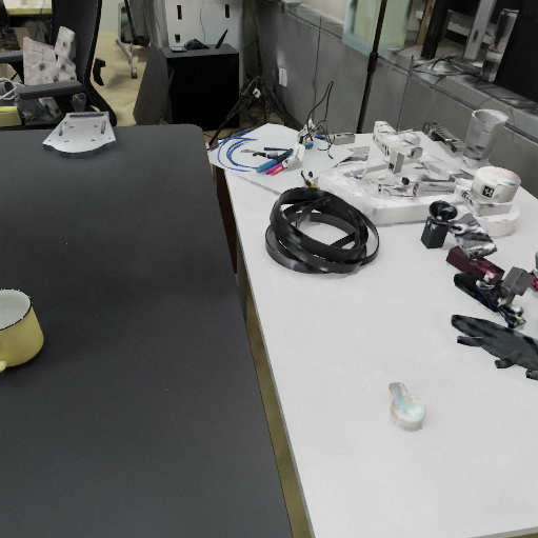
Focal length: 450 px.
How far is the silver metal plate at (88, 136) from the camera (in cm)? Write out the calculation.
True size ≈ 17.7 cm
Edge pixels: (47, 137), (113, 133)
Apparent size = √((113 − 47)² + (137 − 133)²) = 66 px
Distance = focal length × true size ÷ apparent size = 450 × 17.7 ÷ 66 = 120.7 cm
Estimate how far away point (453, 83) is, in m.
1.727
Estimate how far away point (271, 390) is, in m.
1.585
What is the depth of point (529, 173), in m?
1.513
